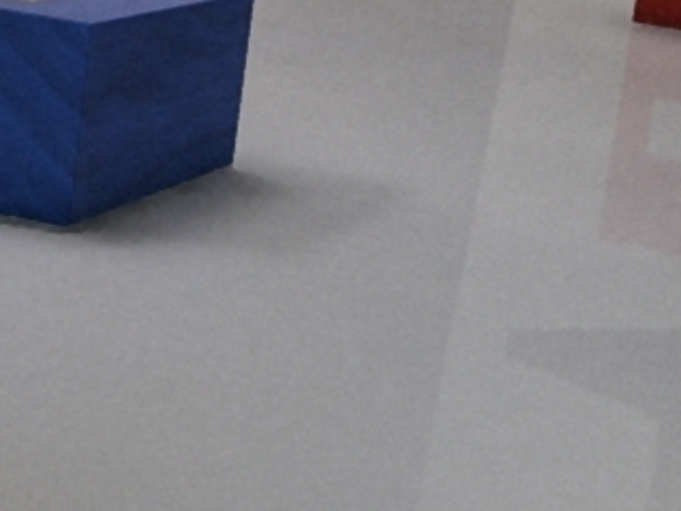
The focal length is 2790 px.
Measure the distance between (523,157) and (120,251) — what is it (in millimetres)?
97

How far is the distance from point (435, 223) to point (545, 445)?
84mm

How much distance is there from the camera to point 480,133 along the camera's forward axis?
35.1cm

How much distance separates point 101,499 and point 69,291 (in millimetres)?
58

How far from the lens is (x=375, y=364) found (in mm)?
220

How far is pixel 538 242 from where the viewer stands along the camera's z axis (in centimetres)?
28.2

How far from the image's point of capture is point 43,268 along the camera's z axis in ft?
0.783

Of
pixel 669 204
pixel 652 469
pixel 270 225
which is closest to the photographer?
pixel 652 469

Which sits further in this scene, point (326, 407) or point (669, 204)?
point (669, 204)

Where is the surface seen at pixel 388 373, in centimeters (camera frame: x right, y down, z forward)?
(0.4, 0.9, 21.8)

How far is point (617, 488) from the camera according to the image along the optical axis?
194 millimetres

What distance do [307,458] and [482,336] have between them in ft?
0.157

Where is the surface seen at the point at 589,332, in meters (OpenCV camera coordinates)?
(0.022, 0.007, 0.243)

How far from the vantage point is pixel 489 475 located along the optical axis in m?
0.192

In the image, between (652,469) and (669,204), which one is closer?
(652,469)

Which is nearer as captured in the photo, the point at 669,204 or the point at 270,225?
the point at 270,225

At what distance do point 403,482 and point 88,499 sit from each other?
0.079ft

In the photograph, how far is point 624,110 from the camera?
1.284ft

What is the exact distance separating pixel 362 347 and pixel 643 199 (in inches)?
3.86

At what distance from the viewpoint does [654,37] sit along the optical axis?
493mm

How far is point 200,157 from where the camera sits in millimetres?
288

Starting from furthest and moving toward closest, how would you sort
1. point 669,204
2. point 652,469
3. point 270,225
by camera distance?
point 669,204, point 270,225, point 652,469

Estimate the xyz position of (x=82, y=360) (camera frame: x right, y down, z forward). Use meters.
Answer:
(-0.019, 0.008, 0.209)
